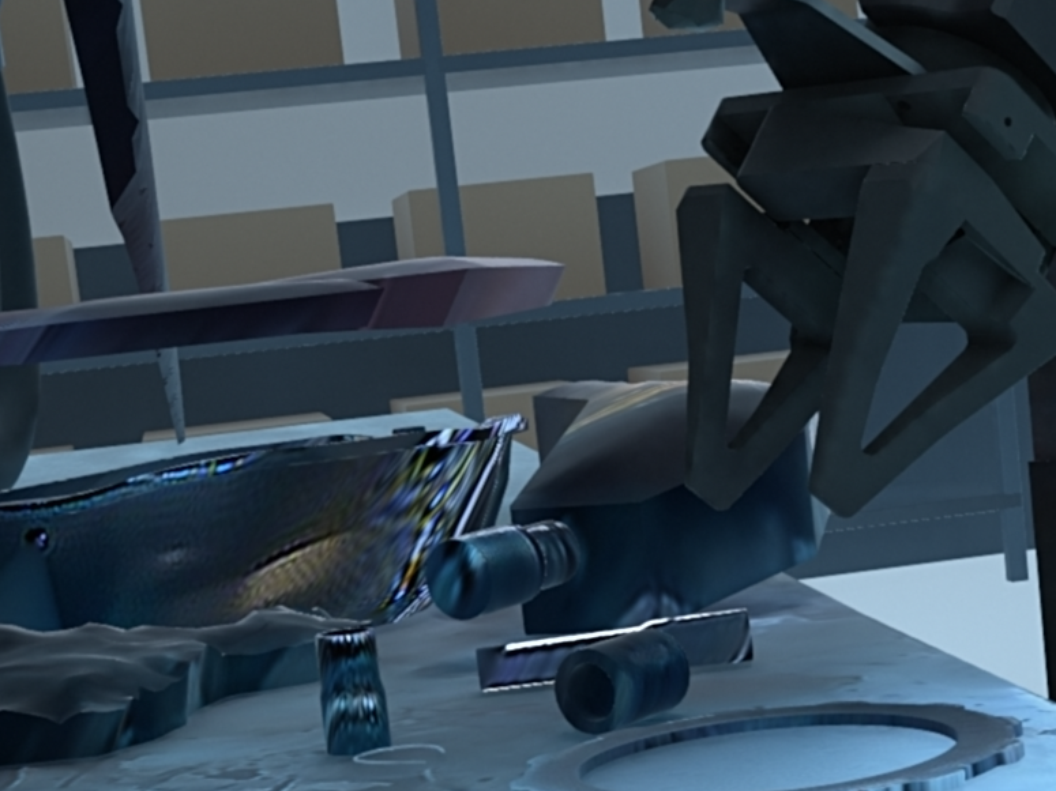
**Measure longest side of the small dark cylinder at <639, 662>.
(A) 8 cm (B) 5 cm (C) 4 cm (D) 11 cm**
C

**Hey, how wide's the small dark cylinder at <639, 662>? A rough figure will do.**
2 cm

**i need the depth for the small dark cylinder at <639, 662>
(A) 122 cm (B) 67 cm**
B

